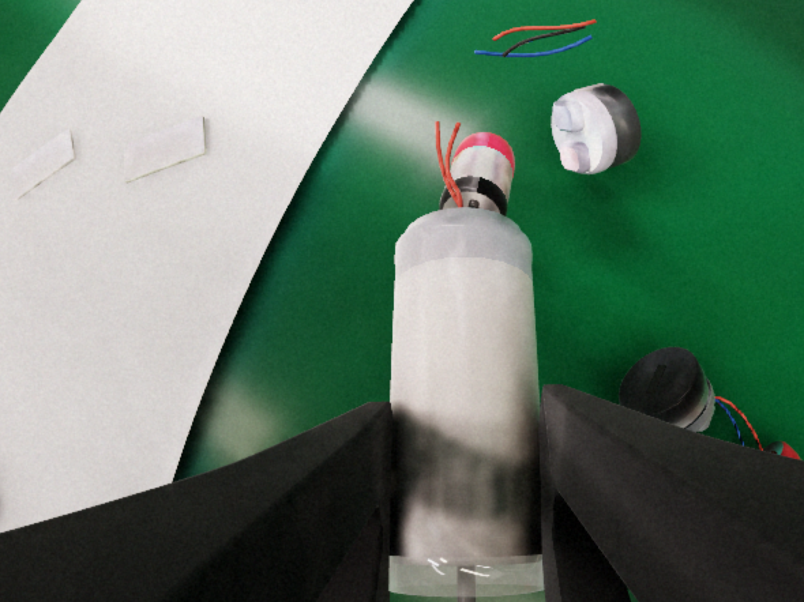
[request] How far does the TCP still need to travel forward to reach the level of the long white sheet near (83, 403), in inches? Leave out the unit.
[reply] 2.4
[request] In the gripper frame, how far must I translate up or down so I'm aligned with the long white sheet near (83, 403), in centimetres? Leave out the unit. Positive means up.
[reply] -3.4
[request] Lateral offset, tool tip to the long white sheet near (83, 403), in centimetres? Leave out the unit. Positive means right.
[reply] -11.3
